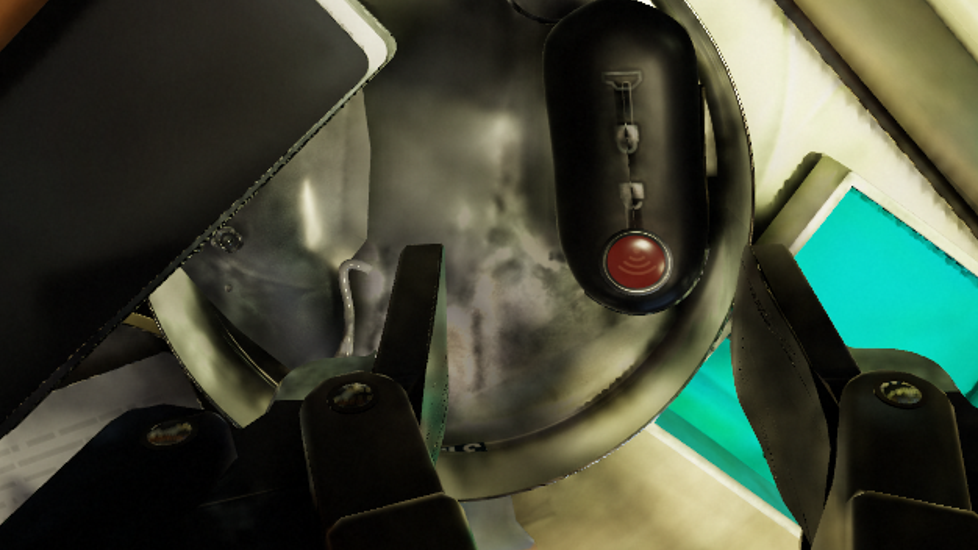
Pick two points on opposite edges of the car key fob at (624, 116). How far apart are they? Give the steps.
Actual size: about 3.2 cm
Edges: (550, 134), (704, 98)
Apparent size = sqrt((704 - 550)^2 + (134 - 98)^2) = 158 px
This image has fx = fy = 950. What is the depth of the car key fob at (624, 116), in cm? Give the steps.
Distance from the camera = focal length * actual size / apparent size = 950 * 3.2 / 158 = 19.2 cm
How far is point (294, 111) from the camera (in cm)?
15.9
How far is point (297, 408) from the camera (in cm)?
11.2
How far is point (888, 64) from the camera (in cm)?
18.0
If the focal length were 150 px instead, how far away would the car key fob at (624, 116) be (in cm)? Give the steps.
Distance from the camera = focal length * actual size / apparent size = 150 * 3.2 / 158 = 3.0 cm
